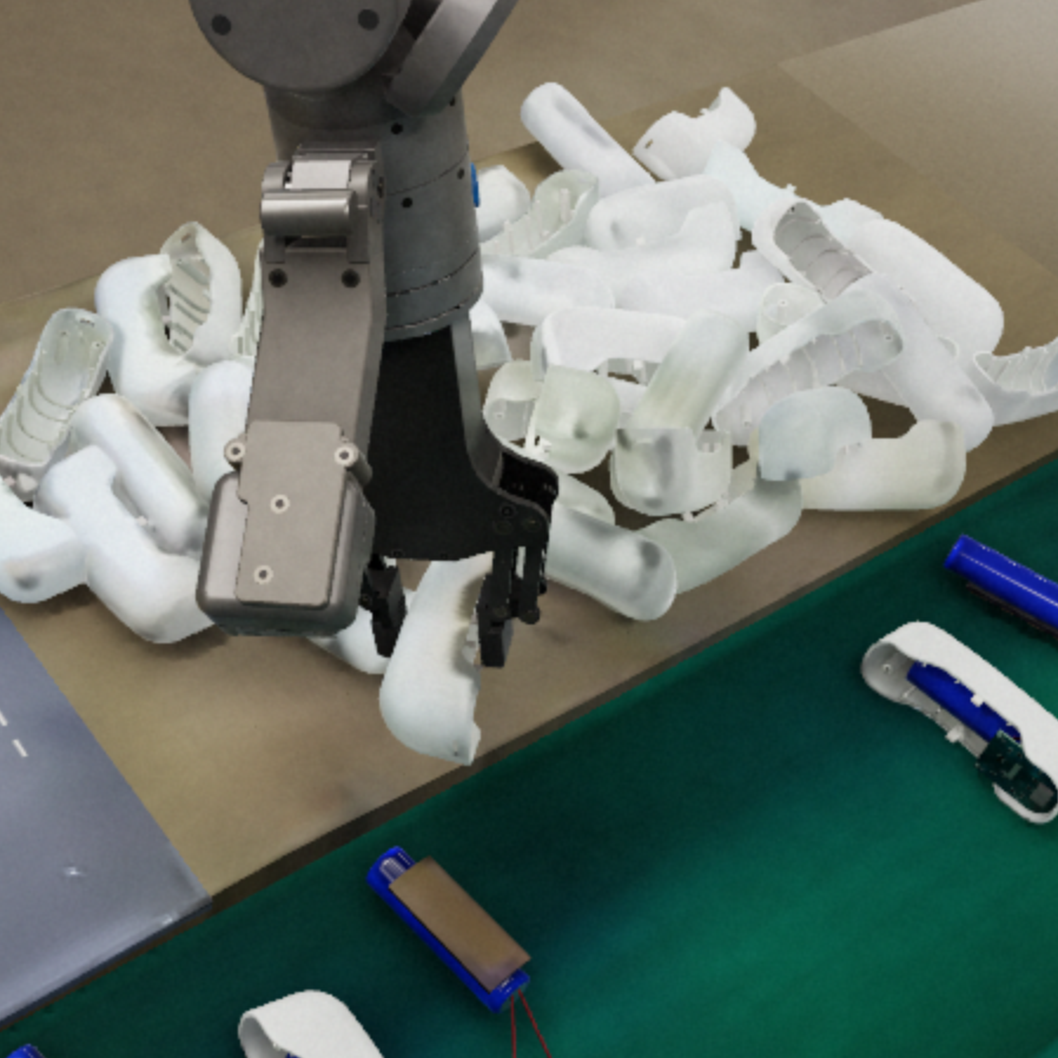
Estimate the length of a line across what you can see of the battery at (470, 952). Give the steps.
Physical span ≈ 2.3 cm
Opposite edges: (450, 970), (501, 927)
Span in the image = √((501 - 450)² + (970 - 927)²) = 67 px
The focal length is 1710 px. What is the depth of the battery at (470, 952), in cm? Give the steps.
Depth = focal length × physical span / span in the image = 1710 × 2.3 / 67 = 58.7 cm
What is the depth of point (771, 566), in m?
0.760
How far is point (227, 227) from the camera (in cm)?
207.3
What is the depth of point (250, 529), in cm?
45.2
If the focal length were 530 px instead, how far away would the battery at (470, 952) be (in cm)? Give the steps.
Depth = focal length × physical span / span in the image = 530 × 2.3 / 67 = 18.2 cm
